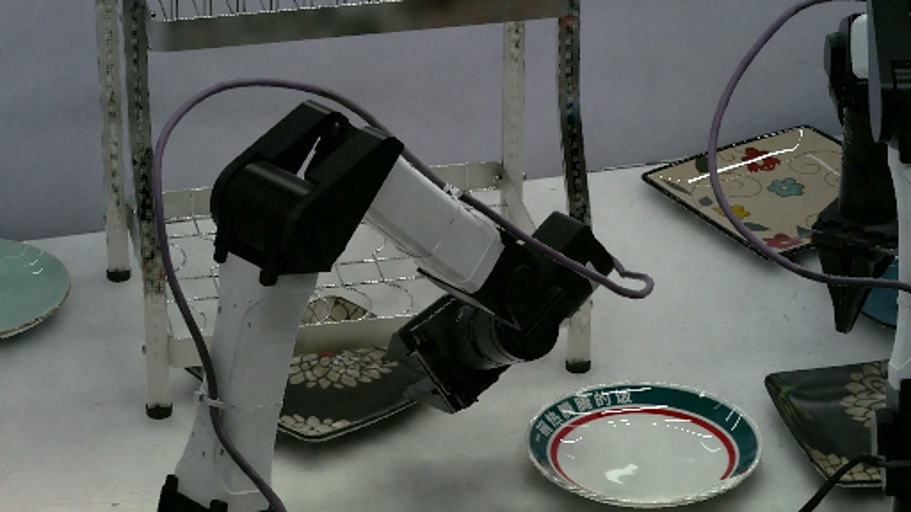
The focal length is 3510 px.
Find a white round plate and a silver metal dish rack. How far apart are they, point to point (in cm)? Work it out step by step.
White round plate: pixel (596, 452), depth: about 303.5 cm
Silver metal dish rack: pixel (107, 50), depth: about 320.9 cm
Gap across the image: about 56.8 cm
Depth gap = 320.9 - 303.5 = 17.4 cm
Distance = sqrt(gap across the image^2 + depth gap^2) = sqrt(56.8^2 + 17.4^2) = 59.4 cm
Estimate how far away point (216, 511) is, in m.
2.637
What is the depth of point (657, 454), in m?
3.032
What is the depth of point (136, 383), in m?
3.154
